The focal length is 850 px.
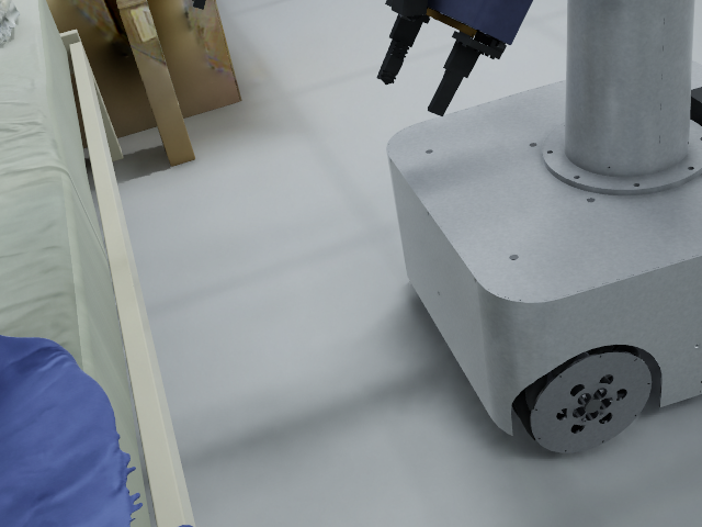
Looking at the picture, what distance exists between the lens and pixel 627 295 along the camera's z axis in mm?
1090

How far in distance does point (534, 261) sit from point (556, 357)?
5.10 inches

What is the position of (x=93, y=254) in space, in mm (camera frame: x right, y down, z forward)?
(-351, -13, 1157)

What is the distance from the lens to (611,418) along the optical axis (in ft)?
4.007

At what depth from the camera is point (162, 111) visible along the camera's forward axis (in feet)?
6.956

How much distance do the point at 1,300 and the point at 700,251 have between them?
0.854m

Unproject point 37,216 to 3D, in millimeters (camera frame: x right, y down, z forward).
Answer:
(-400, -60, 1083)

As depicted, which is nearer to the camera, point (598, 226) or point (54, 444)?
point (54, 444)

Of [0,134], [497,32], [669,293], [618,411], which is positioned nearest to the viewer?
[497,32]

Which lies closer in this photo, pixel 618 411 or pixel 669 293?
pixel 669 293

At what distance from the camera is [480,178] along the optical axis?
4.320 feet

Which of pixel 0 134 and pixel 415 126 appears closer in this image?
pixel 0 134

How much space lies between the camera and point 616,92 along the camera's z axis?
1.167m

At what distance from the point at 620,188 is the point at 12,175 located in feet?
2.831

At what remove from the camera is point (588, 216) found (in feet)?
3.906

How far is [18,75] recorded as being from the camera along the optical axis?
1.531 metres

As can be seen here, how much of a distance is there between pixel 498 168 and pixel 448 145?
0.119 m

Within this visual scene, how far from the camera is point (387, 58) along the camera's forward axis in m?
0.790

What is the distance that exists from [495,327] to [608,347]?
0.163 metres

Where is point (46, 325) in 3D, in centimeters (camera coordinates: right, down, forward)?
(-32.1, 6.5, 89.2)

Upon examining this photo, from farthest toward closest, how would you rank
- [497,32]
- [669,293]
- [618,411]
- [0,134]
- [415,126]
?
[415,126] → [0,134] → [618,411] → [669,293] → [497,32]

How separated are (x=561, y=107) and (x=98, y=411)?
1000mm

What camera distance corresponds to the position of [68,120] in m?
1.562
